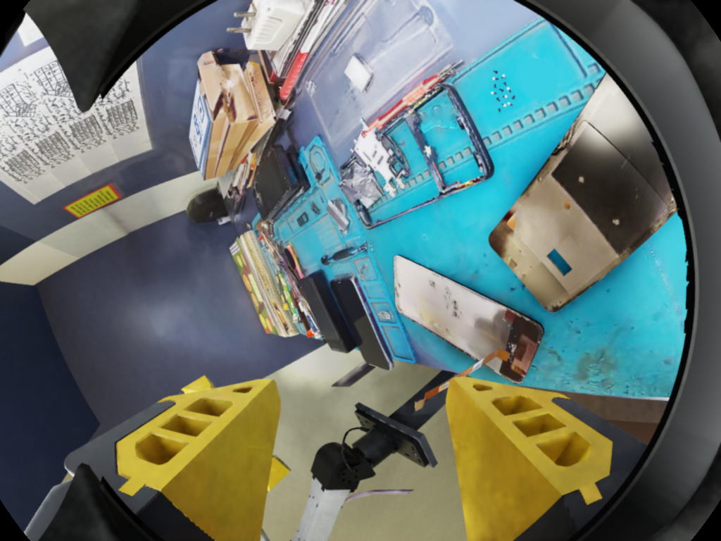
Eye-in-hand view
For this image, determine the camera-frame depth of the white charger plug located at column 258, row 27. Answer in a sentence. Looking through the camera, the white charger plug located at column 258, row 27 is about 0.192 metres away.
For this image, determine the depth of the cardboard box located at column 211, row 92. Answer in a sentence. Looking through the camera, the cardboard box located at column 211, row 92 is about 0.245 metres away.
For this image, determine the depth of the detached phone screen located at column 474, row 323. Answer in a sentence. Looking through the camera, the detached phone screen located at column 474, row 323 is about 0.232 metres away.
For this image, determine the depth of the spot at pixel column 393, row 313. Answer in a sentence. Looking through the camera, the spot at pixel column 393, row 313 is about 0.329 metres away.
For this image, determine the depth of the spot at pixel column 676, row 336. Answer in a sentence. Looking through the camera, the spot at pixel column 676, row 336 is about 0.097 metres away.
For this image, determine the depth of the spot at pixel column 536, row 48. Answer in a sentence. Looking through the camera, the spot at pixel column 536, row 48 is about 0.106 metres away.
